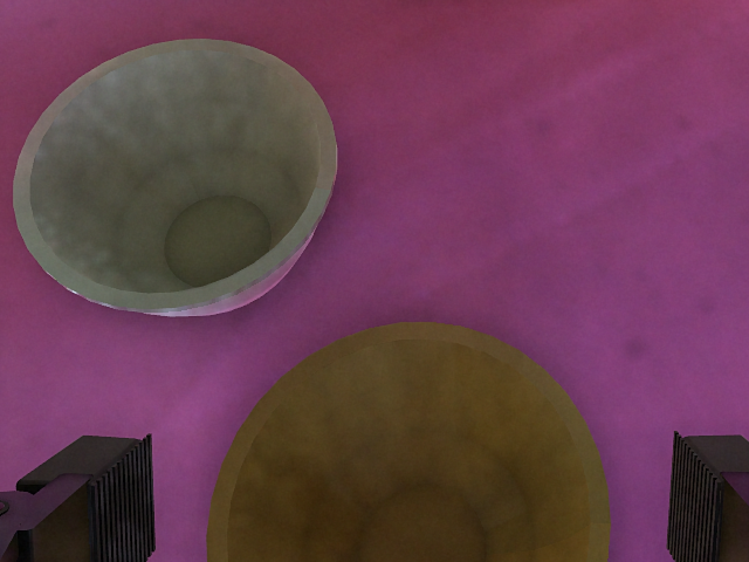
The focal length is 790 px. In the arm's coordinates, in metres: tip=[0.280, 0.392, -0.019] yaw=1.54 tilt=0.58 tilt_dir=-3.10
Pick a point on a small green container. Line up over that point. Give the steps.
Small green container: pixel (201, 172)
Going straight down, the gripper lands at: (432, 524)
Error right in the picture ≈ -0.053 m
Error up in the picture ≈ 0.076 m
Picture right, in the arm's axes = (cos(yaw), sin(yaw)) = (cos(1.54), sin(1.54)) = (0.031, 1.000)
Picture up, in the arm's axes = (-sin(yaw), cos(yaw)) = (-1.000, 0.031)
Move = error right · picture right + error up · picture up = -0.053 · (0.031, 1.000) + 0.076 · (-1.000, 0.031) = (-0.078, -0.051) m
Goal = tip + move = (0.280, 0.392) + (-0.078, -0.051) = (0.202, 0.341) m
Length of the move = √((-0.078)² + (-0.051)²) = 0.093 m
Lined up to begin with (within 0.02 m)? 0.093 ≥ 0.02, so no
